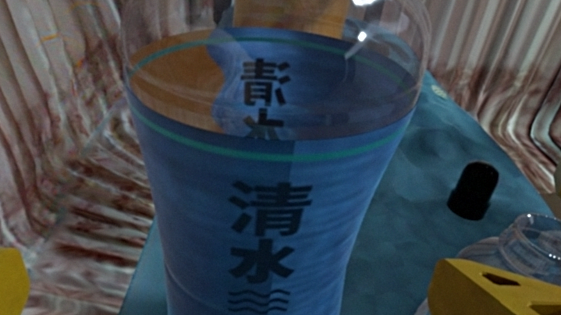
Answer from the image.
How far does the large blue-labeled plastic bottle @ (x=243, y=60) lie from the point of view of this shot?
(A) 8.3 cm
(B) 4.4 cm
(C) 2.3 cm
(A)
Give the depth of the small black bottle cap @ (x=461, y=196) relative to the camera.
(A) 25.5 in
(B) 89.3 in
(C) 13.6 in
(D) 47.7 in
(C)
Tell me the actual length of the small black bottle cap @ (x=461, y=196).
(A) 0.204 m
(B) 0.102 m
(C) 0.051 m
(C)
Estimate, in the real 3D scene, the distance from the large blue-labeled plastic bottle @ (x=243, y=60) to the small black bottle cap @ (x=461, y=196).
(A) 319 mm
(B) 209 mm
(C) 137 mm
(A)
